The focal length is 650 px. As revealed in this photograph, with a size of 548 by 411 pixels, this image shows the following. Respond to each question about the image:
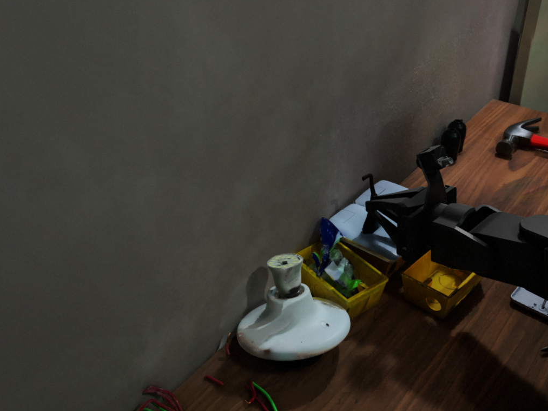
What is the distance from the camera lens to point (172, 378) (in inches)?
28.90

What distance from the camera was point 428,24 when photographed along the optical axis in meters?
0.972

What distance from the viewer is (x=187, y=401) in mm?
729

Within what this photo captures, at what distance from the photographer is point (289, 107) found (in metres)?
0.740

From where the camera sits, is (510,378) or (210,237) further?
(510,378)

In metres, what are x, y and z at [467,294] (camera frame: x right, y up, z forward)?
(0.256, -0.118, 0.865)

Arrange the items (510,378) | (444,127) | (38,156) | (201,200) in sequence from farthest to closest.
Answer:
(444,127)
(510,378)
(201,200)
(38,156)

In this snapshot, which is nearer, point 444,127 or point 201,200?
point 201,200

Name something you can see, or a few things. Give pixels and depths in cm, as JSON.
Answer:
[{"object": "white lamp holder", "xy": [265, 325], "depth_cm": 76.4}, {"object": "led bulb without cover", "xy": [288, 277], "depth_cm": 75.1}]

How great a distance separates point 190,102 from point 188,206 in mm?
109

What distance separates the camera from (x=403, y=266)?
91.6cm

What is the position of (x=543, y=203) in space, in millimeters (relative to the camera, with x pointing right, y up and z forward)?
(431, 3, 1041)

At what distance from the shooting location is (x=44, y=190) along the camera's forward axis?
1.639 ft

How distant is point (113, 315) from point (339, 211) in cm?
41.8

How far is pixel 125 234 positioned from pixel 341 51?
14.30 inches

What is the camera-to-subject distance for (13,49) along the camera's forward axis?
439 millimetres

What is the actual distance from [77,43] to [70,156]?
0.285 feet

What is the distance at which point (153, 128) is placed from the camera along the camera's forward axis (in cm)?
57.4
